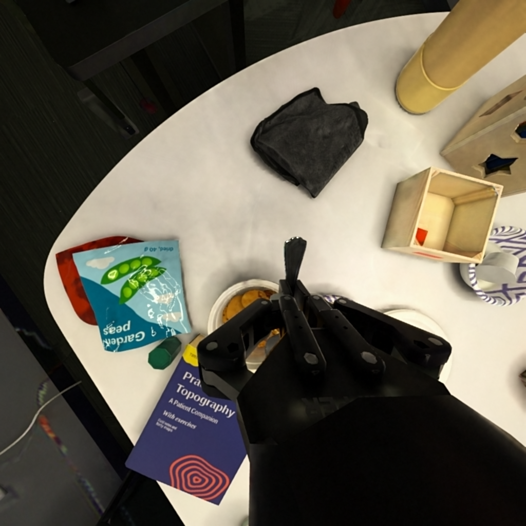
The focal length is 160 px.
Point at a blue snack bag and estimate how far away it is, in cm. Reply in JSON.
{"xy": [130, 299], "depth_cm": 25.9}
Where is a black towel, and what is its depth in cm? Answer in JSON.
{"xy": [317, 143], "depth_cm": 26.6}
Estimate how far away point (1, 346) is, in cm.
86.2
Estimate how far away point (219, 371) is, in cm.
7.4
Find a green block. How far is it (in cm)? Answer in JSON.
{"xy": [156, 360], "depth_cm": 26.9}
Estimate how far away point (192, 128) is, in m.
0.288
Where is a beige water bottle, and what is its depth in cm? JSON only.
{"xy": [466, 36], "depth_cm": 20.8}
